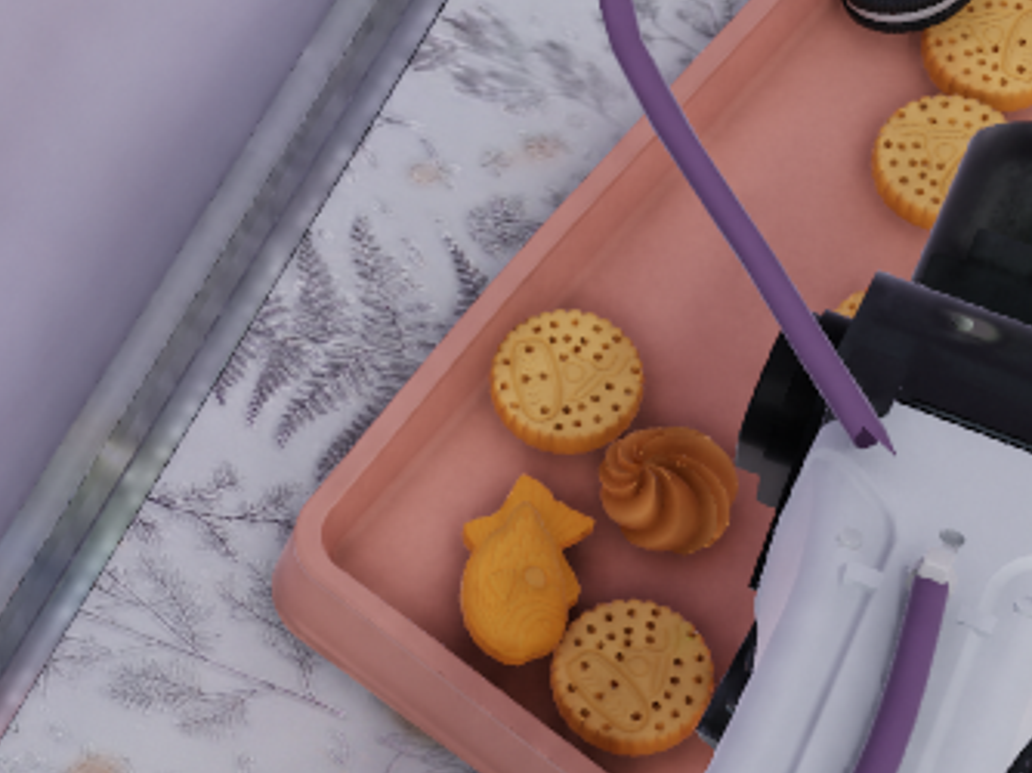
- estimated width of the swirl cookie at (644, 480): 1.7 in
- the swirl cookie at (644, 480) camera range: 37.7 in
